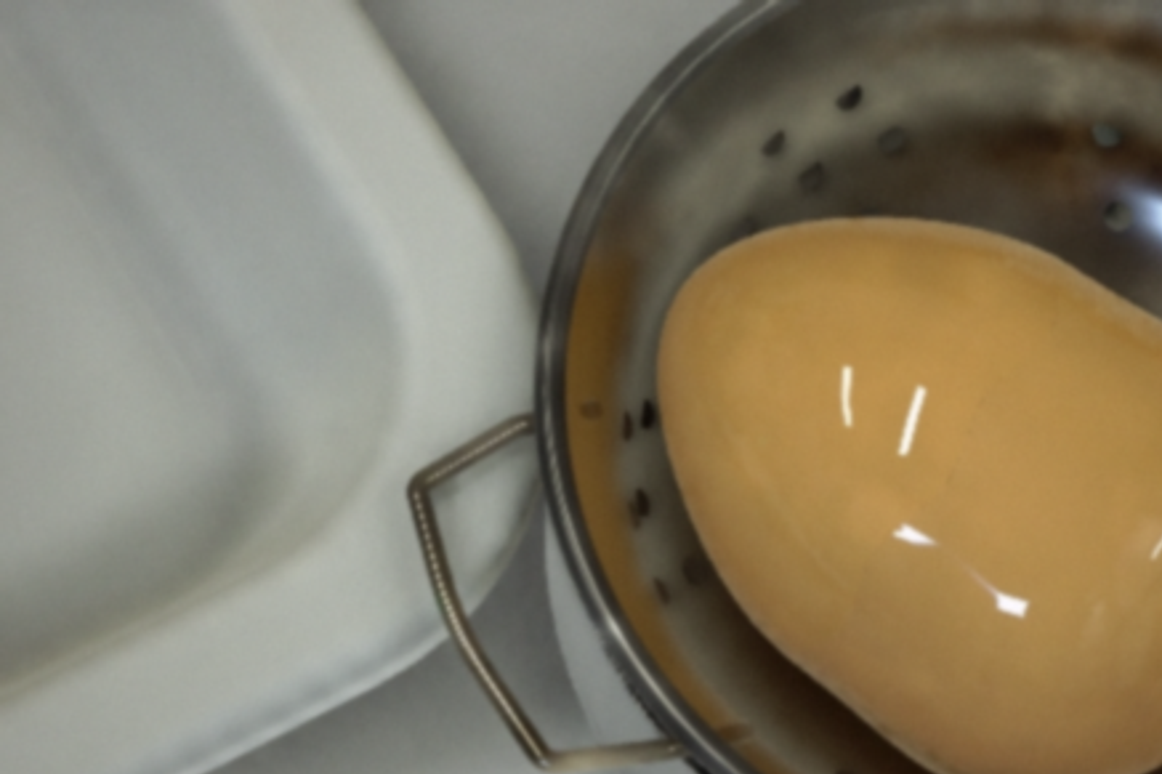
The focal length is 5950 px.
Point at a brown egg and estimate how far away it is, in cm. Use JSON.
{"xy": [913, 445], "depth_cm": 52.4}
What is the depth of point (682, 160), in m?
0.552
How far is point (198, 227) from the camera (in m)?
0.564
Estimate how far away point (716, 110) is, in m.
0.554
